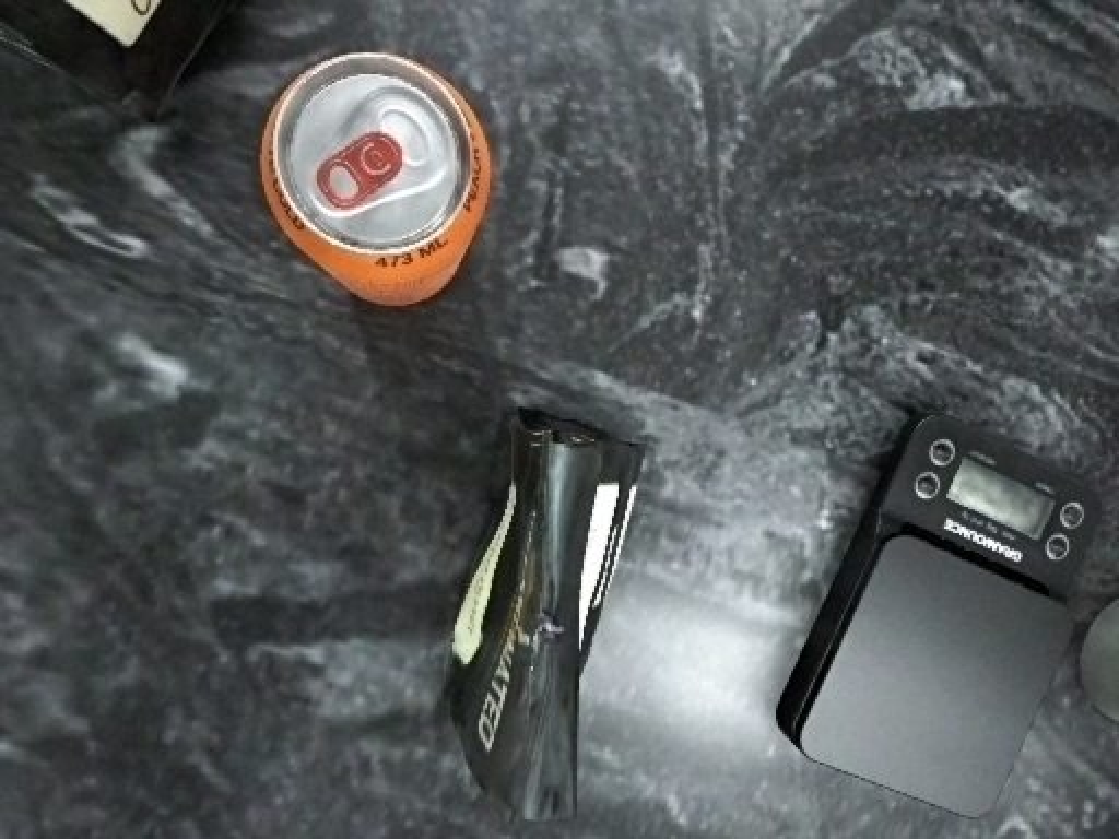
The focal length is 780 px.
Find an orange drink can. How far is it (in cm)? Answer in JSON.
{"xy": [385, 210], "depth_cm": 22.0}
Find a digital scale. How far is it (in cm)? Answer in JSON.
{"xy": [932, 553], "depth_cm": 40.2}
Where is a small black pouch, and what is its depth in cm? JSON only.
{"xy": [519, 743], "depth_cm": 25.3}
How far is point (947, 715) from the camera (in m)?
0.413
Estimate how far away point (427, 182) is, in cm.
22.2
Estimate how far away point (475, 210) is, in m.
0.232
